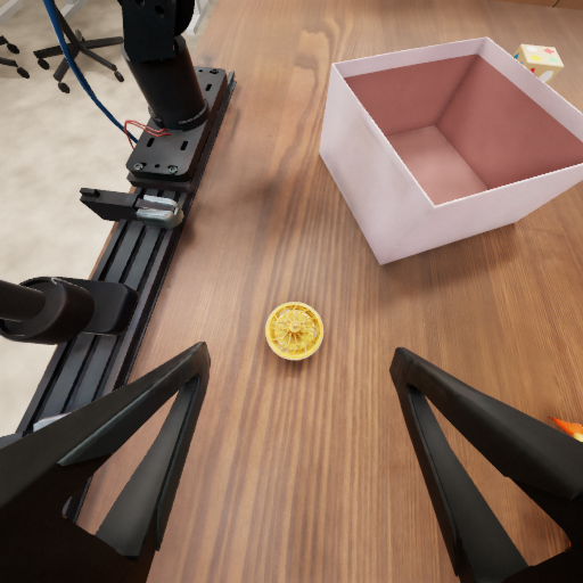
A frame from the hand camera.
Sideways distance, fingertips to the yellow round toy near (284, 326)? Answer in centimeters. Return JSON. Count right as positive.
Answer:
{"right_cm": -1.5}
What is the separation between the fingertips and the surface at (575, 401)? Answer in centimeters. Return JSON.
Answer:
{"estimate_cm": 28.2}
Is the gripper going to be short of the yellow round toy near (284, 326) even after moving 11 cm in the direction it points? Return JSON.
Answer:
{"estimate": false}
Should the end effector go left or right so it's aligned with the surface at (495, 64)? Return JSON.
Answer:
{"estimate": "right"}
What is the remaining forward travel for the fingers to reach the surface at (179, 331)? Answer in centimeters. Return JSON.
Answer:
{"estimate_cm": 8.7}
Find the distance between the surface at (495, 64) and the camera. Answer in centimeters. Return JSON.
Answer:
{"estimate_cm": 23.5}
